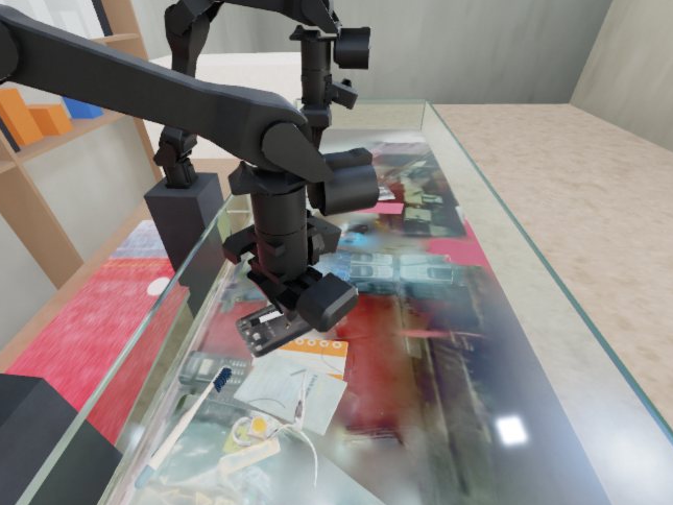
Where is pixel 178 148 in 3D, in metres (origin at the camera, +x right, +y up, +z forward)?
(-0.381, 0.245, 0.680)

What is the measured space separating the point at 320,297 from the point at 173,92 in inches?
8.72

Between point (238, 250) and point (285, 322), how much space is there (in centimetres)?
13.1

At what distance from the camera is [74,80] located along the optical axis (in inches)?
7.12

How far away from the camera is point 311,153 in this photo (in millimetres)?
258

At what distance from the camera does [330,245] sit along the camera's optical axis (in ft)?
1.271

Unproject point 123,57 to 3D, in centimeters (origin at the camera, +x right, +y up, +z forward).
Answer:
(-14.9, 13.4, 19.2)

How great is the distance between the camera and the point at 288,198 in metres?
0.286

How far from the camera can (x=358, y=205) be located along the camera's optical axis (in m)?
0.325

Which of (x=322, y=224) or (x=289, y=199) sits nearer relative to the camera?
(x=289, y=199)

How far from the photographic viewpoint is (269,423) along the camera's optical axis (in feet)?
1.118

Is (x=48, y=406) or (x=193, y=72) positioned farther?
(x=193, y=72)

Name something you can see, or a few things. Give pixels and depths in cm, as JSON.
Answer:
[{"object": "cream toothbrush", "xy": [147, 470], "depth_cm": 29.5}]

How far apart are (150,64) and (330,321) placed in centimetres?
26.9

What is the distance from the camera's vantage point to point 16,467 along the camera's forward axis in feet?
1.152

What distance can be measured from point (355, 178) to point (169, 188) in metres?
0.648

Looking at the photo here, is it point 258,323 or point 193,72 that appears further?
point 193,72

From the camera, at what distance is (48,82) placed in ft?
0.578
